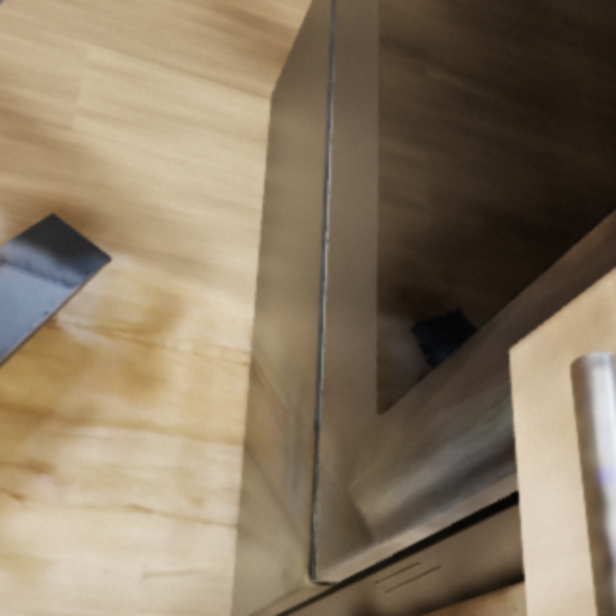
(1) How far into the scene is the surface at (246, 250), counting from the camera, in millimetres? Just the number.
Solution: 1092
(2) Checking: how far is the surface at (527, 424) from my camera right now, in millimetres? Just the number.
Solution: 241
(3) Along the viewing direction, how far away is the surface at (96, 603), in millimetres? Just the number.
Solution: 823
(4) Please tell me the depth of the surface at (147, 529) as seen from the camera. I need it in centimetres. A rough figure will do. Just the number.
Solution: 88
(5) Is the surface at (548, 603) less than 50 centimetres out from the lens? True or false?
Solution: true
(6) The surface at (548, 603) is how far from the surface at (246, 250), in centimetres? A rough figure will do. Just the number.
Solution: 91
